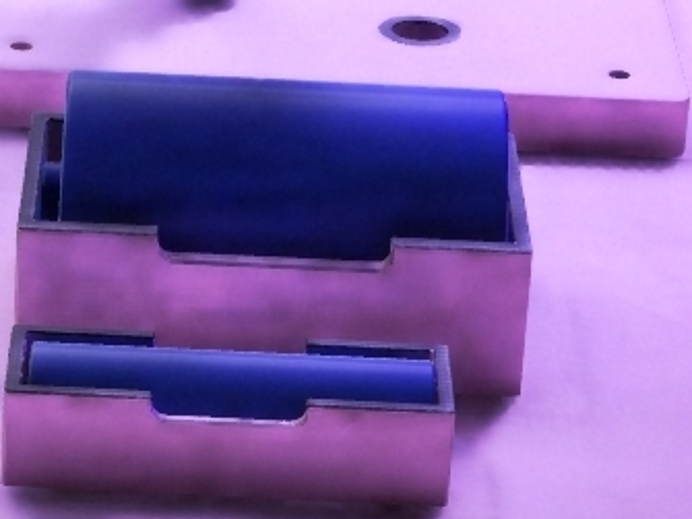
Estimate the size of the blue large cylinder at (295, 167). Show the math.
True size ≈ 5.8 cm
Edge pixels: (62, 157), (510, 178)
Apparent size = √((510 - 62)² + (178 - 157)²) = 448 px
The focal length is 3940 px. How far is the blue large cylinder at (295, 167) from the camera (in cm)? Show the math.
Distance = focal length · true size / apparent size = 3940 · 5.8 / 448 = 51.0 cm
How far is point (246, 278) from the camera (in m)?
0.51
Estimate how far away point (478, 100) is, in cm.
51.5
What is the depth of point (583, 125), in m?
0.58
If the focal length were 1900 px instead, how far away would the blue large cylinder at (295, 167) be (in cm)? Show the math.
Distance = focal length · true size / apparent size = 1900 · 5.8 / 448 = 24.6 cm
